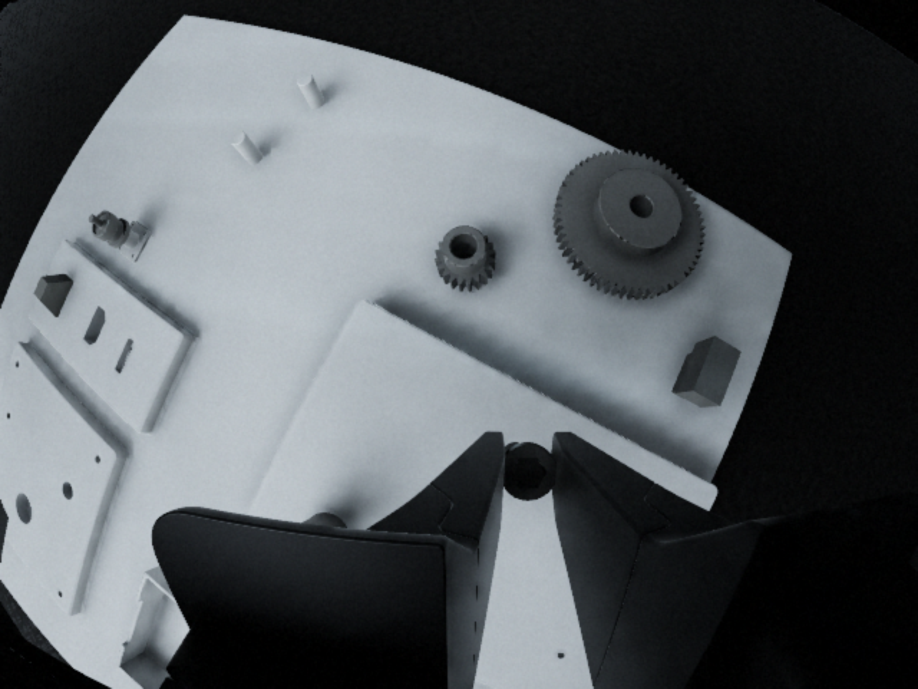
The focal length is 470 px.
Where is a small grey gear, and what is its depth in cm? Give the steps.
Location: (484, 261)
Opposite edges: (437, 268), (493, 249)
Apparent size = sqrt((493 - 437)**2 + (268 - 249)**2) = 59 px
Physical size ~ 2.1 cm
Depth = focal length * physical size / apparent size = 470 * 2.1 / 59 = 16.7 cm
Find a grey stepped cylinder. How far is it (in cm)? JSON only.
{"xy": [108, 223], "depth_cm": 16.4}
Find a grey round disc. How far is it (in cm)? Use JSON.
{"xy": [640, 214], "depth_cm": 17.0}
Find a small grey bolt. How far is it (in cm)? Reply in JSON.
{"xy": [537, 483], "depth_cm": 10.1}
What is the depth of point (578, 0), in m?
0.207
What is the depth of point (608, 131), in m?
0.193
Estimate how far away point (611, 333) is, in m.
0.171
